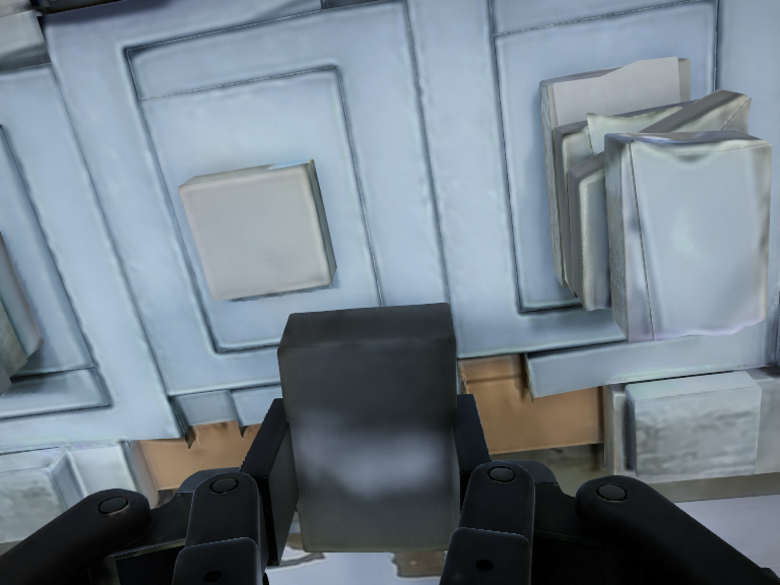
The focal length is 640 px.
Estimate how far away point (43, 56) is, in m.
0.26
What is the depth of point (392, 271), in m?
0.28
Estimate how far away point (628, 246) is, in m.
0.18
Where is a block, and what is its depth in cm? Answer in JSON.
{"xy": [349, 392], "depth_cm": 14.3}
